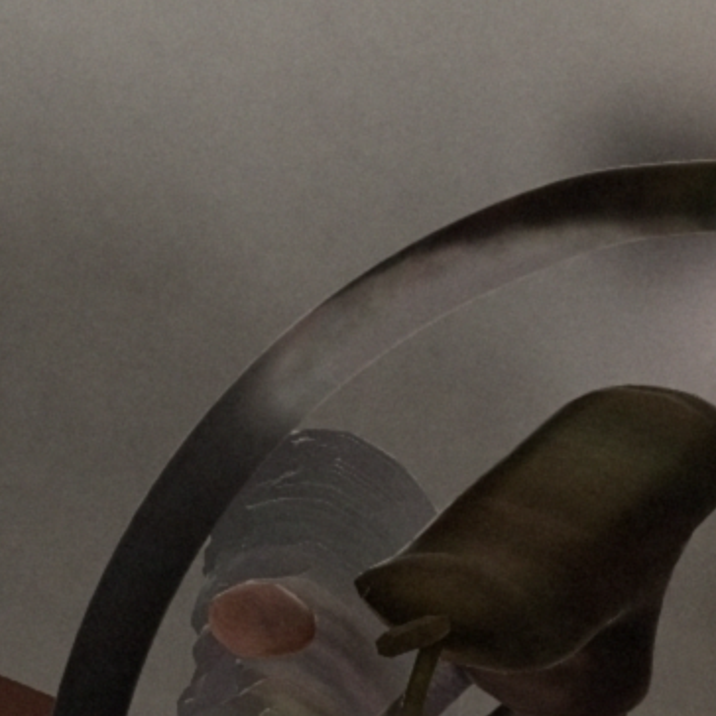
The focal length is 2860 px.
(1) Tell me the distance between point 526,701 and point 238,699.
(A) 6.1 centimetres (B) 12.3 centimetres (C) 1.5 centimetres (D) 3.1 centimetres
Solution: (B)
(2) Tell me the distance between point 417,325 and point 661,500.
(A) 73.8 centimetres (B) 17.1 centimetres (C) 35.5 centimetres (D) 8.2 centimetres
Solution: (B)
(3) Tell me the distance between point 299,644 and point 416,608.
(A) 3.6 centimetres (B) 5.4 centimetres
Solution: (B)
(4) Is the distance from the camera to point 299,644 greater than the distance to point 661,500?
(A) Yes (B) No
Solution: (B)
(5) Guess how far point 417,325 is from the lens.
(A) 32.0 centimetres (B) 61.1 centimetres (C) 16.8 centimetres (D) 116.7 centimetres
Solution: (D)
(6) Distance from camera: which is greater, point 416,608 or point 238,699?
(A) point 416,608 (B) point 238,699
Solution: (B)
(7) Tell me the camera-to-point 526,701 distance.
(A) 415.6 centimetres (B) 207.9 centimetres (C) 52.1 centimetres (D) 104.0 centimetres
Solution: (D)
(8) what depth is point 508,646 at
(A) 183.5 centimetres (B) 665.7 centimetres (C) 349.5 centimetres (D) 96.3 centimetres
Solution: (D)
